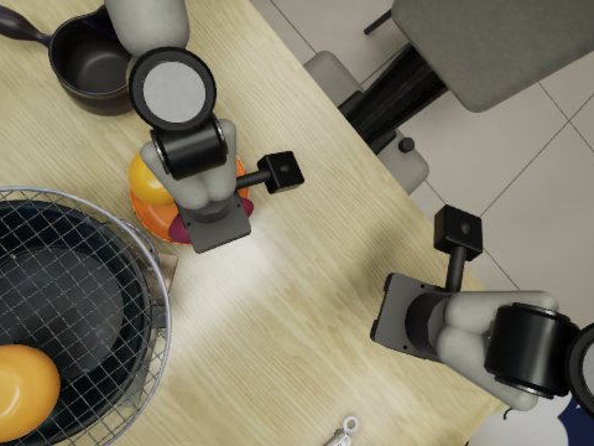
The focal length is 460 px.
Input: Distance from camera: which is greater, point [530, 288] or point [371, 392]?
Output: point [530, 288]
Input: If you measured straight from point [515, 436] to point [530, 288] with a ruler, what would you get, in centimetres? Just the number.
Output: 106.3
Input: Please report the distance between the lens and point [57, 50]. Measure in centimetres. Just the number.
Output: 56.3
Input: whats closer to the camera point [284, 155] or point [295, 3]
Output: point [284, 155]
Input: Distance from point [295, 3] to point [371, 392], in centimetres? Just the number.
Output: 125.6
